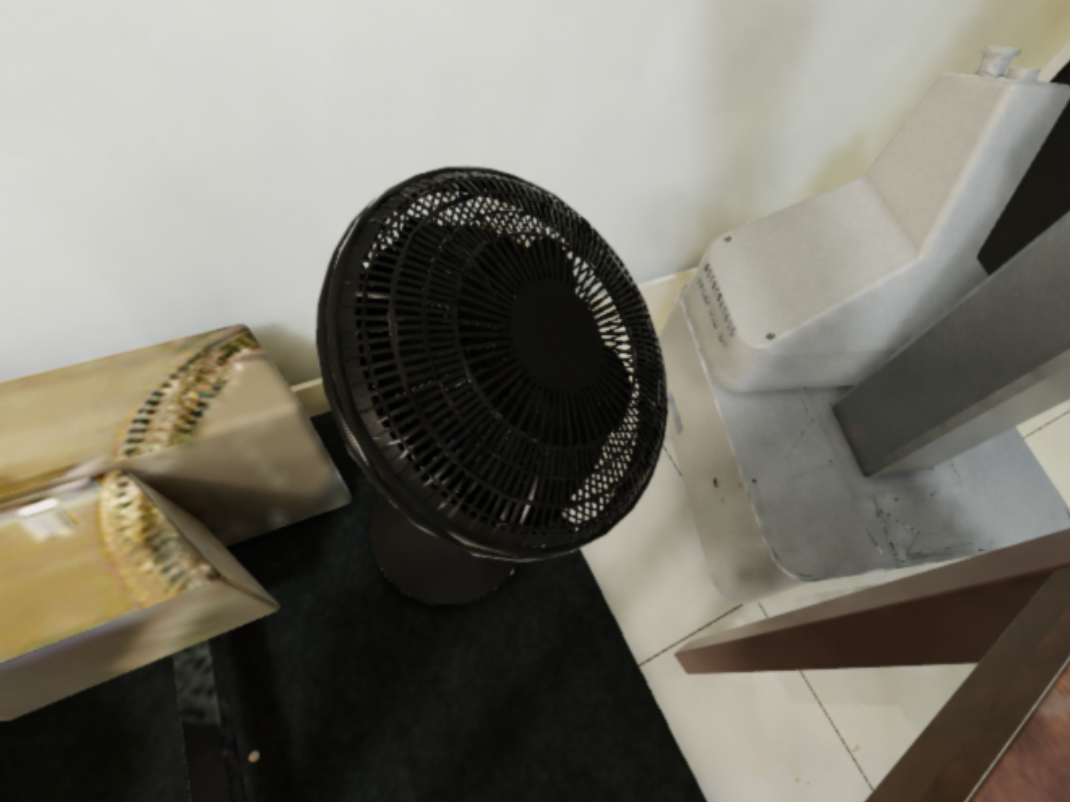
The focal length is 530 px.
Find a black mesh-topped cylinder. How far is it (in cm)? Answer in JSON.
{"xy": [483, 339], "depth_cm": 40.8}
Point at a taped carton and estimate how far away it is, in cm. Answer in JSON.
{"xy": [195, 388], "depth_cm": 59.0}
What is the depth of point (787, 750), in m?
0.79
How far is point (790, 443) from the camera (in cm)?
77.1
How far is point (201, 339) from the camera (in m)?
0.62
